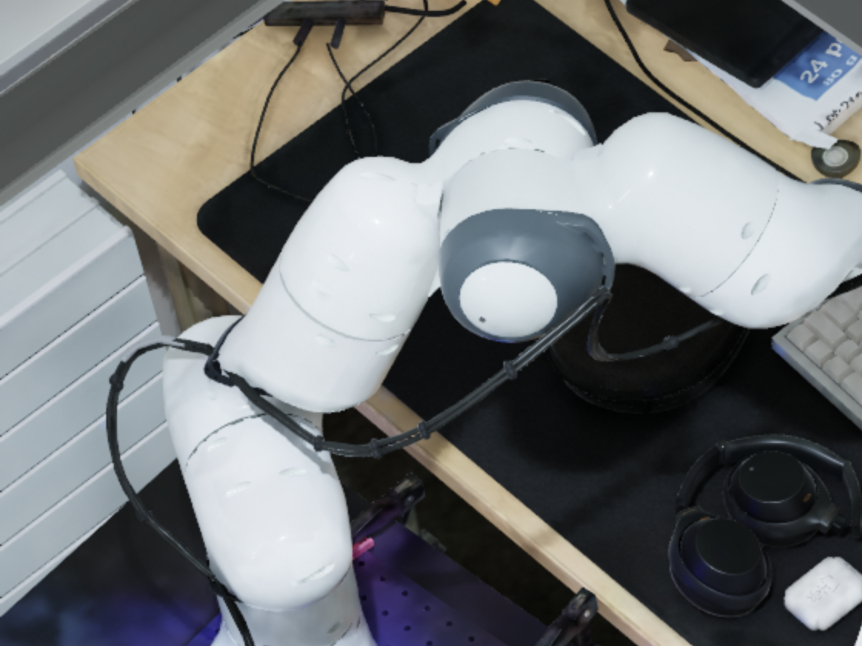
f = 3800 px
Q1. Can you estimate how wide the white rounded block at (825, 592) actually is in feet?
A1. Just about 0.2 ft.

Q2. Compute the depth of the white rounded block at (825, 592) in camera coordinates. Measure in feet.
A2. Depth: 10.4 ft.

